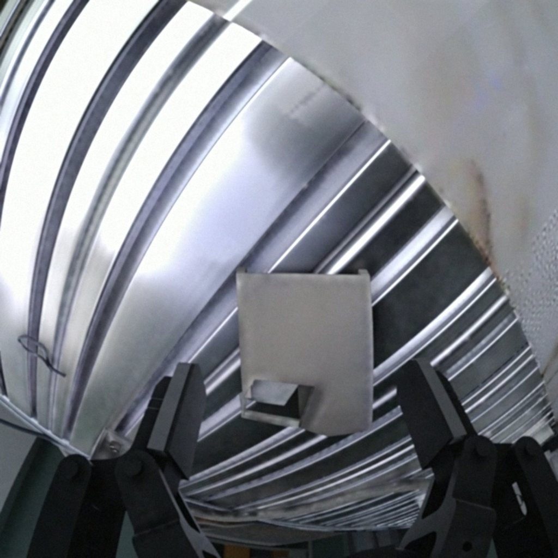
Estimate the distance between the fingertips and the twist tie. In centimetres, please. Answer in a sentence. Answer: The twist tie lies roughly 15.4 cm from the fingertips.
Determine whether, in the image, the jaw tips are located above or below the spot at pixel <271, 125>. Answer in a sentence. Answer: In the image, the jaw tips are below the spot at pixel <271, 125>.
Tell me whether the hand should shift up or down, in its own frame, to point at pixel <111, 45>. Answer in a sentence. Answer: In the gripper's frame, pointing straight at pixel <111, 45> requires the gripper to move up.
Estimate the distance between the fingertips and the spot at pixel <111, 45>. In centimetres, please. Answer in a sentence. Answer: The spot at pixel <111, 45> lies roughly 13.9 cm from the fingertips.
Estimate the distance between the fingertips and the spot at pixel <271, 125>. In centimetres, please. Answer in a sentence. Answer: The spot at pixel <271, 125> lies roughly 8.7 cm from the fingertips.
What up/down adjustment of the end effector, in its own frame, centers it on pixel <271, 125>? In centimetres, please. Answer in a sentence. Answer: The up/down offset of pixel <271, 125> from the tool axis, in the gripper frame, is 8.4 cm up.
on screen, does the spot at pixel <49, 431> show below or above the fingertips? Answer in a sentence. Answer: The spot at pixel <49, 431> appears below the fingertips in the picture.
